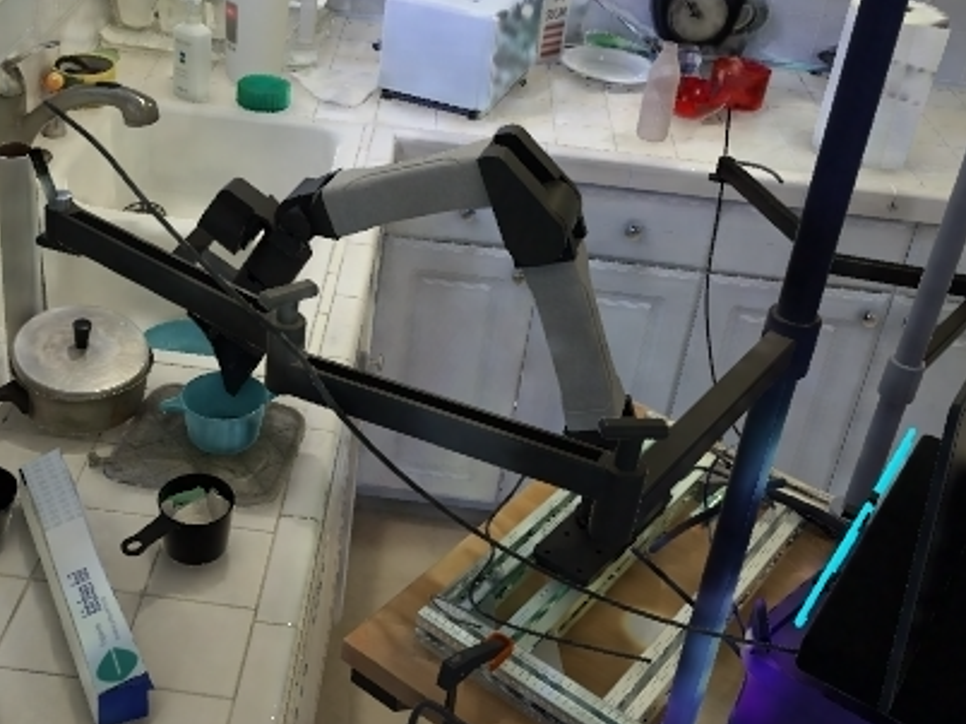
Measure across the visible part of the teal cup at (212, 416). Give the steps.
Real size ≈ 10.2 cm
Edge pixels: (190, 439), (252, 377)
Apparent size = √((252 - 190)² + (439 - 377)²) = 88 px
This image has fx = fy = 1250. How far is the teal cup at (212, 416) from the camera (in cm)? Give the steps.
Depth = focal length × real size / apparent size = 1250 × 10.2 / 88 = 144.9 cm
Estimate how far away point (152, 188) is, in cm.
235.3
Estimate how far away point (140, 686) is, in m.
1.076
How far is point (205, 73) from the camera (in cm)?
229.5
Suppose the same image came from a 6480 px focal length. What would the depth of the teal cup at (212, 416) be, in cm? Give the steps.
Depth = focal length × real size / apparent size = 6480 × 10.2 / 88 = 751.1 cm
